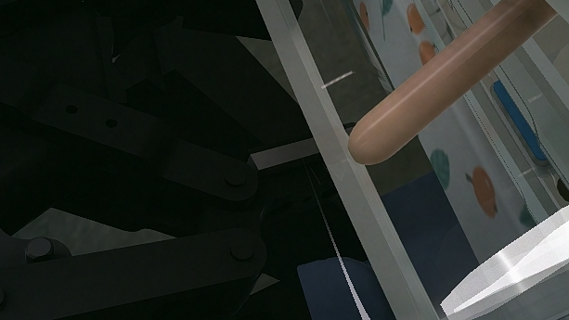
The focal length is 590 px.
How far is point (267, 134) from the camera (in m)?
0.530
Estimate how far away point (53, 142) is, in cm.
13.2
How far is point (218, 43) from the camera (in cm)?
52.3
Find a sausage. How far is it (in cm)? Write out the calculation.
Position in the image: (407, 108)
Opposite edges: (431, 58), (463, 95)
Size in pixels = sqrt((463 - 431)^2 + (95 - 58)^2) = 49 px
Actual size ≈ 1.2 cm
Depth = focal length * actual size / size in pixels = 590 * 1.2 / 49 = 14.4 cm
